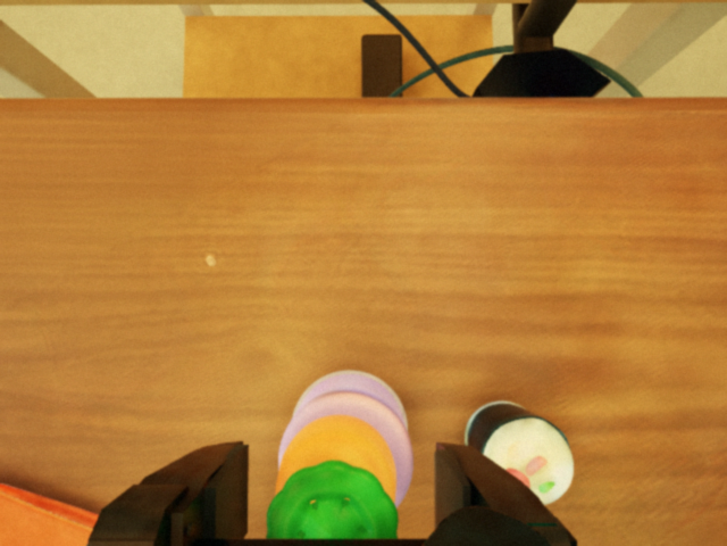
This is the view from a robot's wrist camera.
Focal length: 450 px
**What distance separates pixel (28, 390) from the camera? Reply in plain English.**
Looking through the camera, pixel (28, 390) is about 19.2 centimeters away.

**Quick one: pixel (110, 154) or pixel (381, 18), which is farther out from the camera? Reply in plain English.**
From the camera's viewpoint, the farther of pixel (381, 18) and pixel (110, 154) is pixel (381, 18).

**What is the true 3D distance from pixel (641, 191) to pixel (28, 390)? Reply in plain English.**
As the crow flies, pixel (641, 191) to pixel (28, 390) is 28.3 centimeters.

**For this image, determine the depth of pixel (17, 143). Reply in plain English.**
The camera is separated from pixel (17, 143) by 20.2 centimeters.

**what depth is pixel (140, 145) at
Reply in plain English.**
Along the camera's viewing axis, pixel (140, 145) is 20.2 centimeters out.

